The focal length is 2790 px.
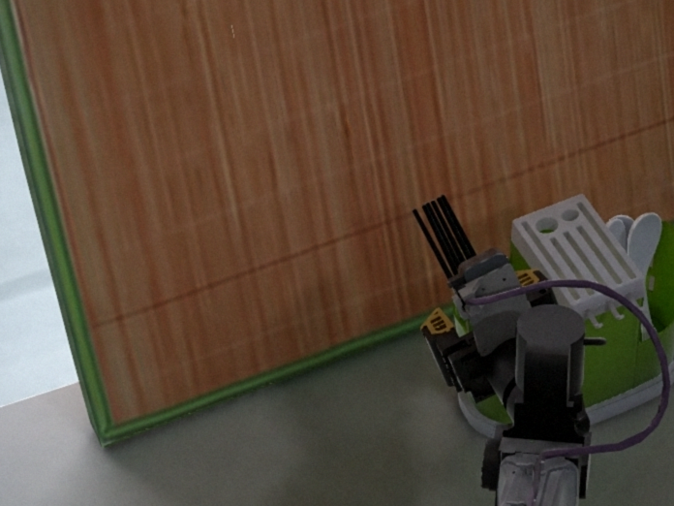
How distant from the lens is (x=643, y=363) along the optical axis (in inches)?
104.35

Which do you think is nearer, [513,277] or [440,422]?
[513,277]

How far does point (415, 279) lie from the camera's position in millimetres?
2729

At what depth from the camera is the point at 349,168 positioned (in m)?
2.68

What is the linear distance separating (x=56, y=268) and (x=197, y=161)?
16.2 centimetres

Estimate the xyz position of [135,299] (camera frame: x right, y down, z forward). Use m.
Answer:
(-0.189, 0.043, 2.611)

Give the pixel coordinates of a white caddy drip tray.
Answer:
[608,406]

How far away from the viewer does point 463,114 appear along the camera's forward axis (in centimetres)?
266.0

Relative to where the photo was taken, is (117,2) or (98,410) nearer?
(117,2)

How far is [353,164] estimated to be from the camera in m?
2.64

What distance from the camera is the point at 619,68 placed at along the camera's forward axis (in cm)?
270.1

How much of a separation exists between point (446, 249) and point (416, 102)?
0.15 metres

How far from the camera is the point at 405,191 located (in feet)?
8.78

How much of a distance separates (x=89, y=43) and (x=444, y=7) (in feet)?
1.14

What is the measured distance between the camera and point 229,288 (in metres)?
2.65

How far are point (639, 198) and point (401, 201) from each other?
0.26 meters

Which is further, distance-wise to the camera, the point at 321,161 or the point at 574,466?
the point at 321,161

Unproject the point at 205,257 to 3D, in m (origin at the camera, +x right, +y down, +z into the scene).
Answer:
(-0.123, 0.004, 2.622)
